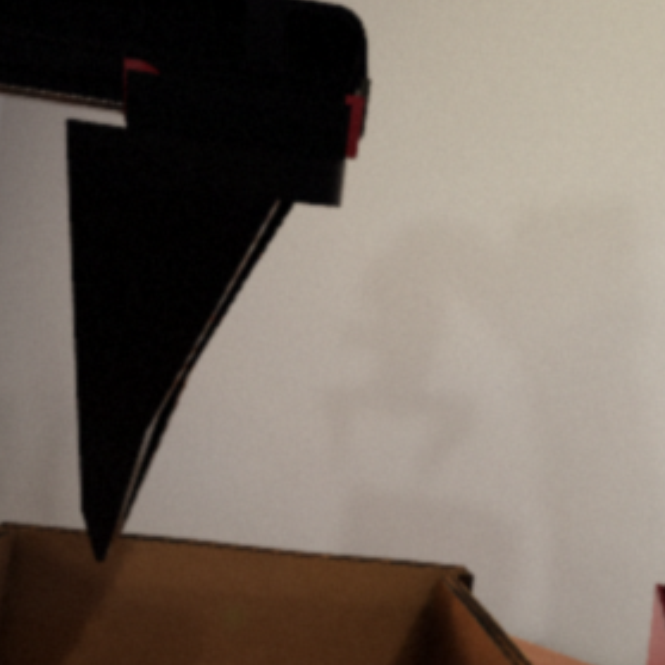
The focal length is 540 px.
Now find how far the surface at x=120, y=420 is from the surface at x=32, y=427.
Approx. 1222 millimeters
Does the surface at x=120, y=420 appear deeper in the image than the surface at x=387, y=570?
No
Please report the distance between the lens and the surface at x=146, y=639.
Approx. 167 millimeters
